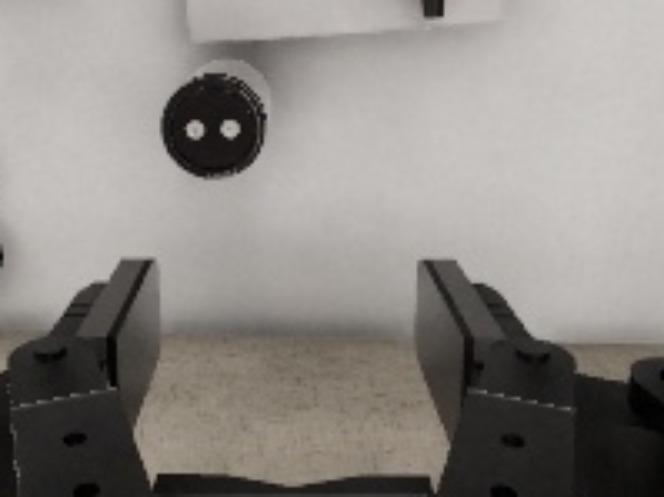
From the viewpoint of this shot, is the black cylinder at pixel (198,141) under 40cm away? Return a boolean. true
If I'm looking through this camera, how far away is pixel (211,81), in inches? approximately 8.0in
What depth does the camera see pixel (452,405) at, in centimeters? approximately 13.2cm
